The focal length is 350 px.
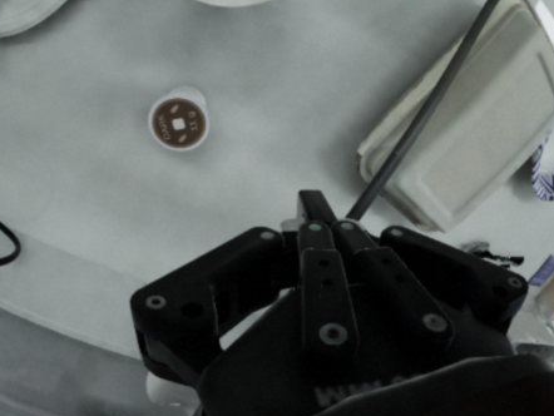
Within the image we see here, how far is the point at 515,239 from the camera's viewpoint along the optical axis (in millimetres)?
465

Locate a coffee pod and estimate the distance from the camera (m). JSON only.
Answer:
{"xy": [172, 123], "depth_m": 0.255}

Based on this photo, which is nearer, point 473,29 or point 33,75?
point 473,29

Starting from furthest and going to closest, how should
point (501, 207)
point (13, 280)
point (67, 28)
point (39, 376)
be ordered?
point (501, 207), point (13, 280), point (39, 376), point (67, 28)

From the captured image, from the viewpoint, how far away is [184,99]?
24.5 cm

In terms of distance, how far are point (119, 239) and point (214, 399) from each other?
360 millimetres

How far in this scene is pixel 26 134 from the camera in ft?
0.929

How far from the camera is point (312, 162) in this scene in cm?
34.3

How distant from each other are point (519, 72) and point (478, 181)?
0.353ft

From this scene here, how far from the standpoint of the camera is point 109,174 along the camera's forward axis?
1.066 feet

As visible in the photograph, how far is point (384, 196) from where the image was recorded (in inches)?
12.53

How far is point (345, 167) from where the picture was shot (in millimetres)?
351

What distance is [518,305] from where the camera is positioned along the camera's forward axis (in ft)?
0.295

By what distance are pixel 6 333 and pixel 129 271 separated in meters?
0.178

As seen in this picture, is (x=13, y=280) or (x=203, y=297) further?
(x=13, y=280)

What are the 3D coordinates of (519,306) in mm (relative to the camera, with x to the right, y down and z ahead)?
(80, 33, 91)

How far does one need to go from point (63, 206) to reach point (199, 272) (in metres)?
0.329

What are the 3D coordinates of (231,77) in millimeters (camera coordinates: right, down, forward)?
(-38, -113, 282)
